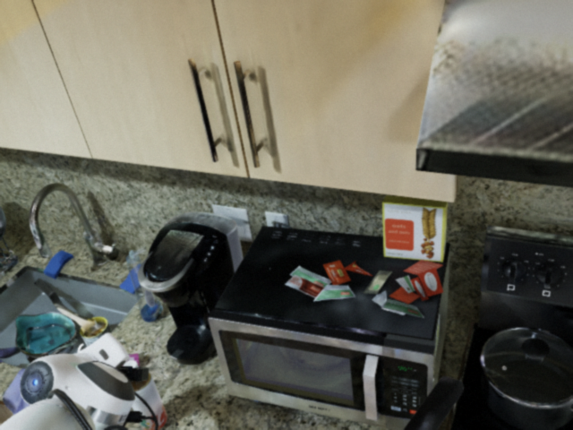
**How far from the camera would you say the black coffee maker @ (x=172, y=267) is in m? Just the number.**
1.40

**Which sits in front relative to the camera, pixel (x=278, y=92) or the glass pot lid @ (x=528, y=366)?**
pixel (x=278, y=92)

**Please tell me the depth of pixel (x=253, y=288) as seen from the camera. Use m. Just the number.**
1.31

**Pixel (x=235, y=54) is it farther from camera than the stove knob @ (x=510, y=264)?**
No

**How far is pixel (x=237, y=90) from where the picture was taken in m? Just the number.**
1.04

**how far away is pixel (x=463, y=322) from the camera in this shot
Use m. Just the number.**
1.53

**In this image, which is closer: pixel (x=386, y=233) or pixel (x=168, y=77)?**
pixel (x=168, y=77)

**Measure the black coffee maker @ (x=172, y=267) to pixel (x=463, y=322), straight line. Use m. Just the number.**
0.77

